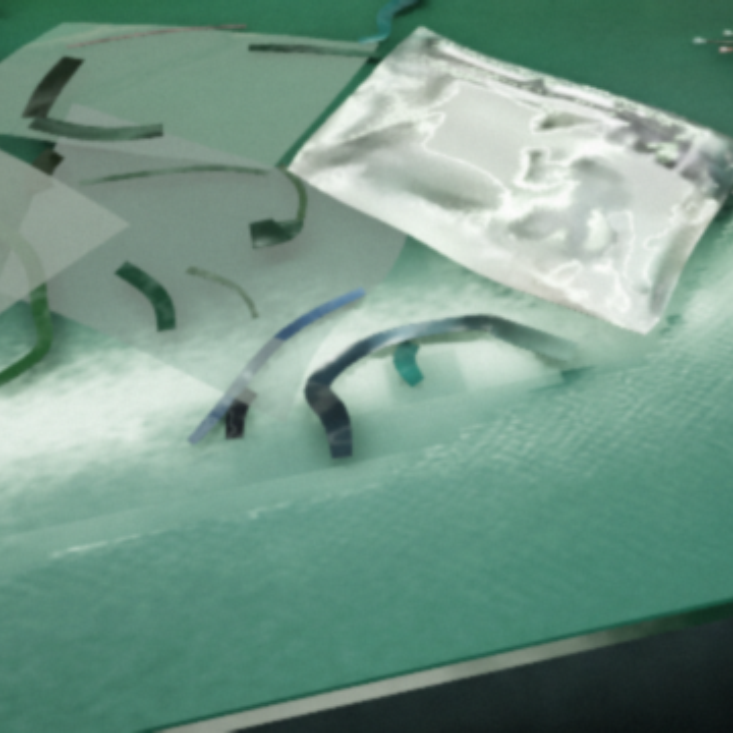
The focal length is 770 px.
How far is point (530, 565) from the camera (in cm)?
21.7
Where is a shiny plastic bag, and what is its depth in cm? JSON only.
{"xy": [516, 141], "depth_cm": 29.1}
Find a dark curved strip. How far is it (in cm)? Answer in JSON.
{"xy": [505, 328], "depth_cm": 25.5}
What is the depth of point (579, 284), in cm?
25.5
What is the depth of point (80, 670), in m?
0.208
